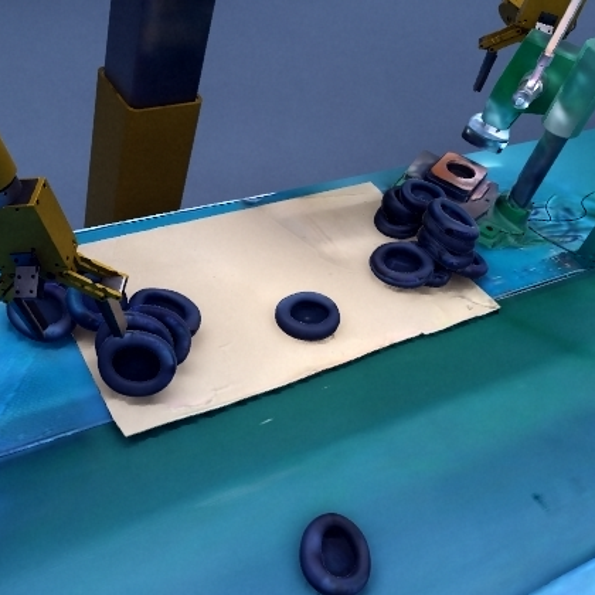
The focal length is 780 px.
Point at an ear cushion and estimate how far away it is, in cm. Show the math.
Position in the image: (136, 367)
Edges: (97, 363), (176, 363)
Span in pixels = 176 - 97 = 79 px
Actual span: about 9.8 cm
Depth = focal length * actual span / span in pixels = 780 * 9.8 / 79 = 96.8 cm
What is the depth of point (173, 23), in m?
1.333
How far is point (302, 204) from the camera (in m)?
1.323
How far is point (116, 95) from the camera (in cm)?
144.7
